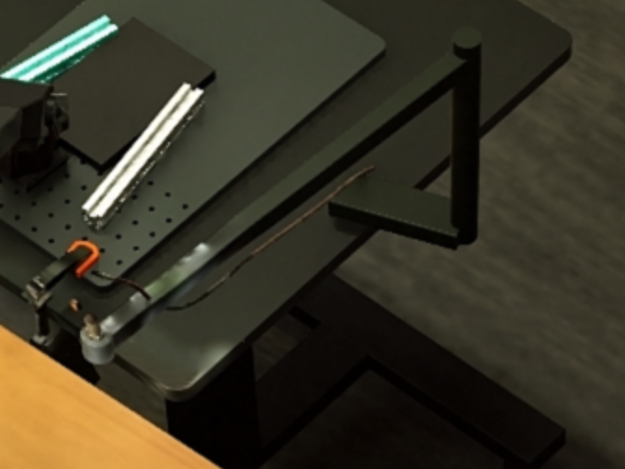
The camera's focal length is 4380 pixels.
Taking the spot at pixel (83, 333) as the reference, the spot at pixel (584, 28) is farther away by 1.7 m.
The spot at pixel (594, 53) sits 5.9 m from the camera.
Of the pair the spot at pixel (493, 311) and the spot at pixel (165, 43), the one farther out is the spot at pixel (493, 311).
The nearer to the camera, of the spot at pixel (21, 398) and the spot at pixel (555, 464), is the spot at pixel (21, 398).
